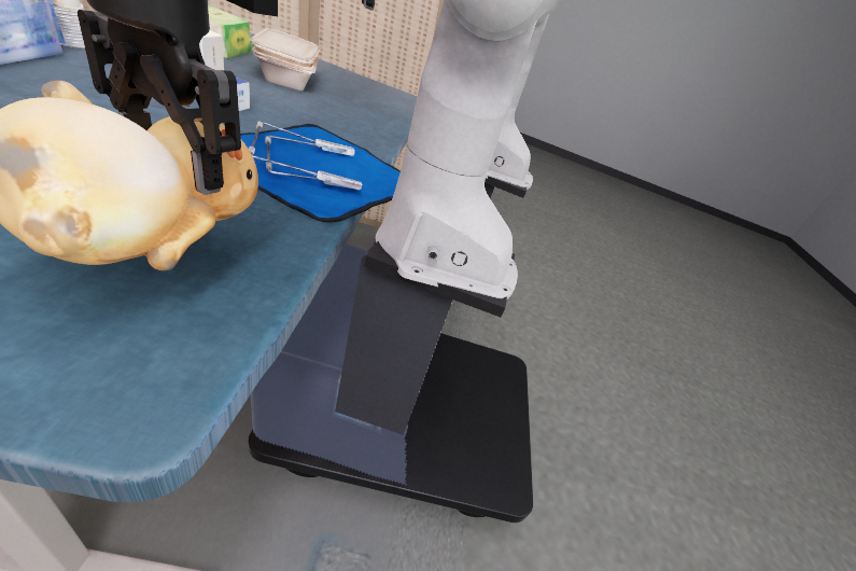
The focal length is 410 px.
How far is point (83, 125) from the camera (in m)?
0.294
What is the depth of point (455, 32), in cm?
47.1
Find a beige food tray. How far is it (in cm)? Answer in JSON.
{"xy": [277, 70], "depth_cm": 96.3}
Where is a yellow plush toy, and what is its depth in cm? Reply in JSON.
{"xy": [27, 176], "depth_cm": 28.2}
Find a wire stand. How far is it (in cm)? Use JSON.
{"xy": [328, 177], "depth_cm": 68.4}
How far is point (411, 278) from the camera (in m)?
0.564
